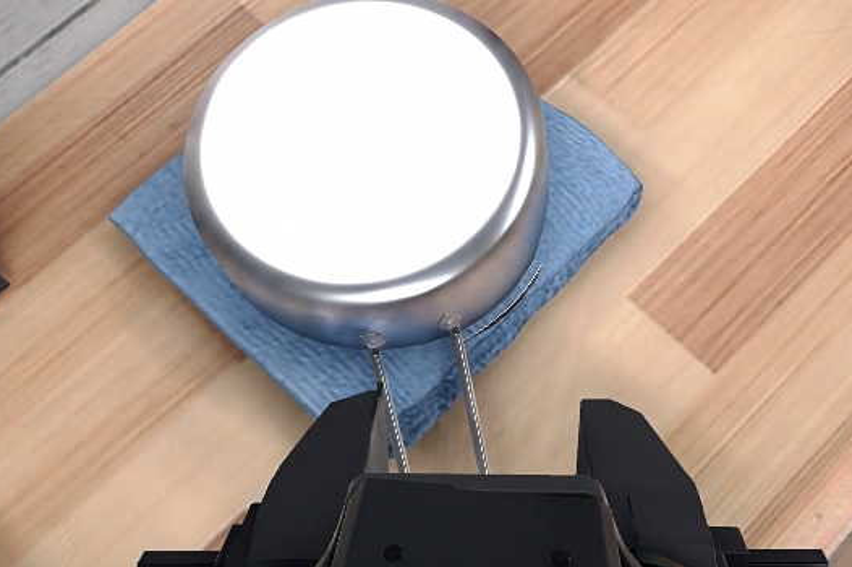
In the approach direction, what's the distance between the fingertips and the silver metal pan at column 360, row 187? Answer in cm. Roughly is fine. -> 6 centimeters
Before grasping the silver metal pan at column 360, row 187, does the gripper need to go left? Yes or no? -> Yes
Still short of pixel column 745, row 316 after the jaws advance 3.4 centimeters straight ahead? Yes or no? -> Yes
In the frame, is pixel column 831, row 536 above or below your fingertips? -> Below
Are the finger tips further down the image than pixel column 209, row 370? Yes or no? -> Yes
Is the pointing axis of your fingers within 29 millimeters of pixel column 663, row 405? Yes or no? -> No
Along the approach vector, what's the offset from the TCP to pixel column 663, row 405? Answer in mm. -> 55 millimeters
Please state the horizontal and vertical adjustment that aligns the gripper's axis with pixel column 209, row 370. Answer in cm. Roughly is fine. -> Left 7 centimeters, down 2 centimeters
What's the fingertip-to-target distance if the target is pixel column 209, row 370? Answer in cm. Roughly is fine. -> 10 centimeters
